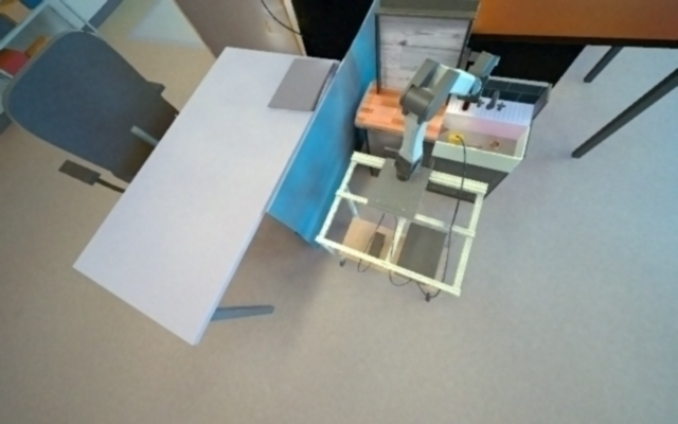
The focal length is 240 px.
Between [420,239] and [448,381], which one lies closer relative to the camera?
[420,239]

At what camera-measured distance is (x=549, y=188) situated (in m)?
1.400

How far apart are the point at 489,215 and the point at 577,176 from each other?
558 mm

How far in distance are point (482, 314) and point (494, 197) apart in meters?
0.685

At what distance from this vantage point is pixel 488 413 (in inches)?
43.66

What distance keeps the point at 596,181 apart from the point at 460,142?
3.159 feet

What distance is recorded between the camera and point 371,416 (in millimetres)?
1191

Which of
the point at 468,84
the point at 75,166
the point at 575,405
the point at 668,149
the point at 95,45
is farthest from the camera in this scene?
the point at 668,149

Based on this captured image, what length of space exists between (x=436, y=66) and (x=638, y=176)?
64.23 inches

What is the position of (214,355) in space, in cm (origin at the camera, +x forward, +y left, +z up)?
(143.9, 76.0, -87.6)

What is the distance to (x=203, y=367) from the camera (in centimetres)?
142.8

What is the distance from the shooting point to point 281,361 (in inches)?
53.38

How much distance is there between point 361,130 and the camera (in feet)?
5.339

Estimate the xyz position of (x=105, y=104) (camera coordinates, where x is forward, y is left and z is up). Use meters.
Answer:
(1.022, 1.012, 0.466)

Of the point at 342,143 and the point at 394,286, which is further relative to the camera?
the point at 394,286

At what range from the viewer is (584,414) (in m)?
1.047

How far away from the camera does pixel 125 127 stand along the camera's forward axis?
44.32 inches
